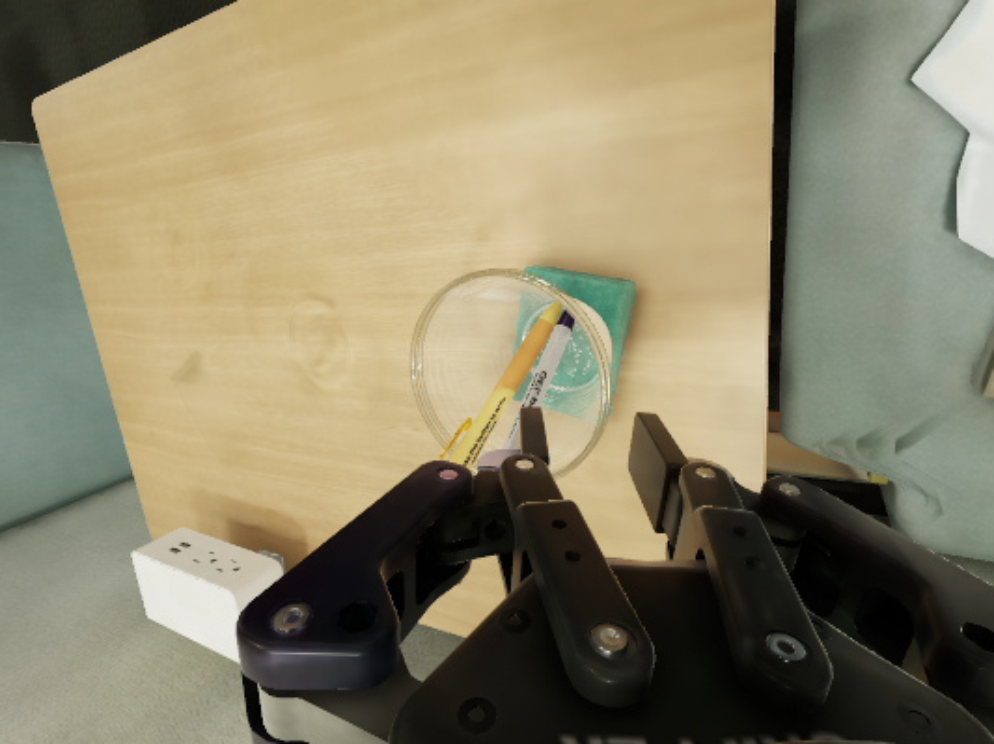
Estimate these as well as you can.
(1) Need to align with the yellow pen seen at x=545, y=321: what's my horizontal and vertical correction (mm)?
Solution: left 6 millimetres, then up 14 millimetres
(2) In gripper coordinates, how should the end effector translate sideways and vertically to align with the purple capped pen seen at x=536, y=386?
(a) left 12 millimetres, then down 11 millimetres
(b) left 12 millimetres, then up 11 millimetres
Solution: a
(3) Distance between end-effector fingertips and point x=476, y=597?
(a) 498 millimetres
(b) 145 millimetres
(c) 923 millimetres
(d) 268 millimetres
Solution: d
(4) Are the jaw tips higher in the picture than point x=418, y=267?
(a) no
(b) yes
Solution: a
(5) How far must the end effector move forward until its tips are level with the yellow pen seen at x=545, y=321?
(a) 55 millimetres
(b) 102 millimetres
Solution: b
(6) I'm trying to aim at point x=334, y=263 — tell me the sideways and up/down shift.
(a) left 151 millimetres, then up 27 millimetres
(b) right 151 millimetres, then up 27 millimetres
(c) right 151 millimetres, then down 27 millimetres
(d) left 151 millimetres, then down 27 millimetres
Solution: a
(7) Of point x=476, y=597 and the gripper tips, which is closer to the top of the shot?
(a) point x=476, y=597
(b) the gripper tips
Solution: b
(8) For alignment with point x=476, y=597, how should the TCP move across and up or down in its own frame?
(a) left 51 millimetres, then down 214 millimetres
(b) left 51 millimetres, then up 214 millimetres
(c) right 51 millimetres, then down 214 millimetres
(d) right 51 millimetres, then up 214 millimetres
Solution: a
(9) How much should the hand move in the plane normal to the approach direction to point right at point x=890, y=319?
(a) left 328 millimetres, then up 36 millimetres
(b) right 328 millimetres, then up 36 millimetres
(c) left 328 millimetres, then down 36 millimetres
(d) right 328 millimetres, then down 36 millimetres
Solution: d
